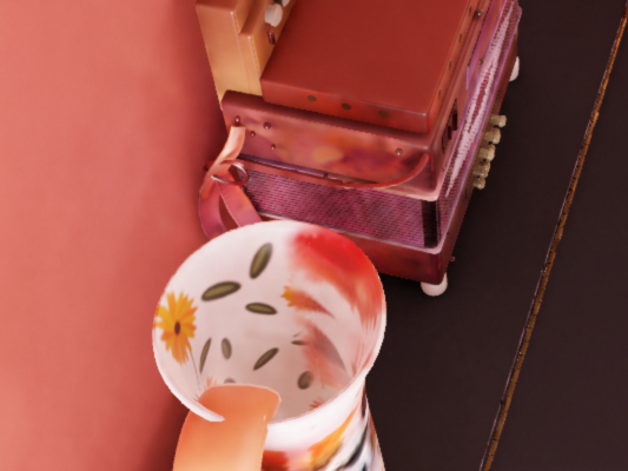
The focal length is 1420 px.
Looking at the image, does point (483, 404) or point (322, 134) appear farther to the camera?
point (483, 404)

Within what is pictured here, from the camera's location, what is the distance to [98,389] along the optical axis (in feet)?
3.238

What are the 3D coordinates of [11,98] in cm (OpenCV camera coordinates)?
(-16.6, -7.5, 78.1)

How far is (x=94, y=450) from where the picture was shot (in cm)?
100.5

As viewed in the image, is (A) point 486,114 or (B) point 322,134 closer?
(B) point 322,134

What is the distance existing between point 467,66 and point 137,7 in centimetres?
25.6

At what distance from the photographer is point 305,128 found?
1.005m

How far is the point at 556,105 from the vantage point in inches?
48.88

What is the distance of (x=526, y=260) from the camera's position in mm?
1152

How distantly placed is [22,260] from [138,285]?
186 millimetres

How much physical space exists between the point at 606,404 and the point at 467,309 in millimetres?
135

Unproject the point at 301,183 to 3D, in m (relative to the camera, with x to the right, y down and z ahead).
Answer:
(-0.010, -0.039, 1.063)

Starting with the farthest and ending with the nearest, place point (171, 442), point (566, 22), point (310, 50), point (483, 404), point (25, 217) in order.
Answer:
point (566, 22), point (171, 442), point (483, 404), point (310, 50), point (25, 217)

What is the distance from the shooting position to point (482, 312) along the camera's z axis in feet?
3.699

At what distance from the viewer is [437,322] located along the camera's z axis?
112.7 centimetres

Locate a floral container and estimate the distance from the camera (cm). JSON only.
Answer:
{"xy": [304, 300], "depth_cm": 82.1}

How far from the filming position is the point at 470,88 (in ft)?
3.496

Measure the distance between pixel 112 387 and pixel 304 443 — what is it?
28.4 cm
